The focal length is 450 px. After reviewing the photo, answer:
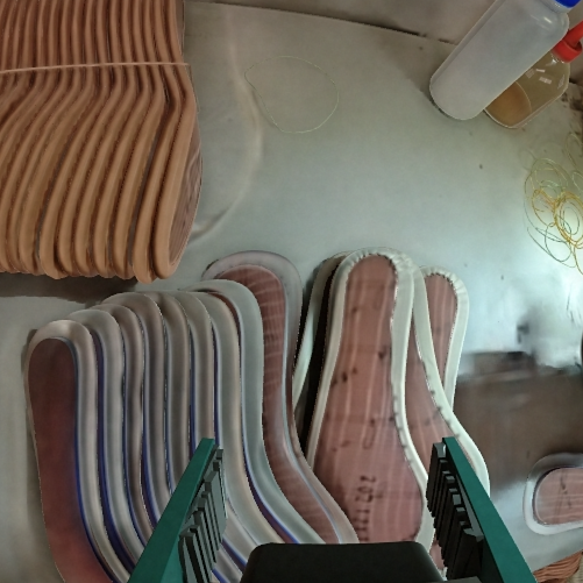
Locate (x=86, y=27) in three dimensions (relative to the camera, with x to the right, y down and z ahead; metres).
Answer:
(-0.151, -0.185, 0.262)

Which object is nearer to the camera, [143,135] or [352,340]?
[143,135]

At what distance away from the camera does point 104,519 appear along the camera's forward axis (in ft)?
0.70

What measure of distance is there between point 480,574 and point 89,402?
0.701ft

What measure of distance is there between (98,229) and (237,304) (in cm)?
9.6

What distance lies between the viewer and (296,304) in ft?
0.91

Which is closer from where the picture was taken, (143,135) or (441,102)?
(143,135)

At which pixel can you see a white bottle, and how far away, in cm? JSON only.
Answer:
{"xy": [519, 15], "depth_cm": 24.7}

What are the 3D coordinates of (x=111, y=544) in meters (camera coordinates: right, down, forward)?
(-0.101, 0.140, 0.210)

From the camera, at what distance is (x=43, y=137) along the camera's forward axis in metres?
0.21

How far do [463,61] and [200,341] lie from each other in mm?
296

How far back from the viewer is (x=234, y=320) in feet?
0.86

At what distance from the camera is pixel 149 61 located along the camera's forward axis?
0.870 ft

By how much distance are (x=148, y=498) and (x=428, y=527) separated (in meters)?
0.16

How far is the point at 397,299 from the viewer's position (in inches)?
11.13

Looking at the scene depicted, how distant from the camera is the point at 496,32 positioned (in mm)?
272

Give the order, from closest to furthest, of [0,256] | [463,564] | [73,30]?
[463,564] < [0,256] < [73,30]

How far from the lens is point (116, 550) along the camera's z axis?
20.8cm

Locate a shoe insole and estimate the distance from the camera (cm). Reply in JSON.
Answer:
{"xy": [66, 353], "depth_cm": 24.1}
